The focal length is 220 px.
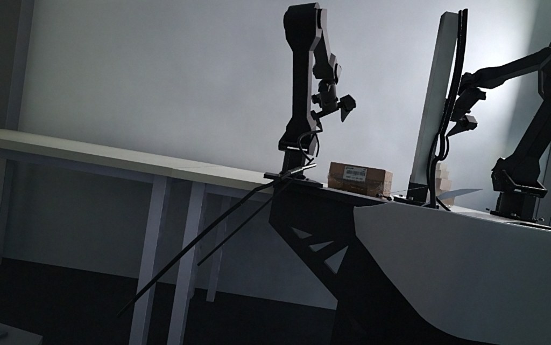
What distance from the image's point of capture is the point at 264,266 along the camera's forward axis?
4.432 feet

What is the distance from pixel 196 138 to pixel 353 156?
0.934 m

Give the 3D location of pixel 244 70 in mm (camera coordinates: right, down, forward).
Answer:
(-184, -593, 1308)

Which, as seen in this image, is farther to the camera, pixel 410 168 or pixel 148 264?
pixel 410 168

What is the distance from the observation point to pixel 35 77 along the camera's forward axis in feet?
4.237

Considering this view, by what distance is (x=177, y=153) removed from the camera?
1.319 metres

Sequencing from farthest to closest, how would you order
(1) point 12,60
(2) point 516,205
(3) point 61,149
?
(1) point 12,60, (3) point 61,149, (2) point 516,205

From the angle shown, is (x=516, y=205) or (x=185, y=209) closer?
(x=516, y=205)

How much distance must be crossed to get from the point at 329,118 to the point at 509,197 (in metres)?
0.884

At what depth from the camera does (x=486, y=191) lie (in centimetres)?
135.5

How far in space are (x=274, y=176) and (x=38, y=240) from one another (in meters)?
1.663

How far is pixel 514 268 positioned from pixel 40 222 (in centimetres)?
196.1

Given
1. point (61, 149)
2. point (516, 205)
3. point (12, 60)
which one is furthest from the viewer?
point (12, 60)

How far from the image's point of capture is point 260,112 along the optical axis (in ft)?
4.323

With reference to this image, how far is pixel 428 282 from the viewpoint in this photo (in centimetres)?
20.3

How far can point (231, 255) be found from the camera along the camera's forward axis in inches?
52.97

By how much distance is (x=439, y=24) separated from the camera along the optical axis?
53.8 cm

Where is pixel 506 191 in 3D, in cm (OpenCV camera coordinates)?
(59.9, 4.9, 57.9)

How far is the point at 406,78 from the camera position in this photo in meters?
1.323

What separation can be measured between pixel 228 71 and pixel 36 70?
110.8 centimetres

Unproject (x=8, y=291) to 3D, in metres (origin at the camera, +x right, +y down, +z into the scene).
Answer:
(-1.275, 0.567, 1.070)

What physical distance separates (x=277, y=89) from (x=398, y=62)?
730mm
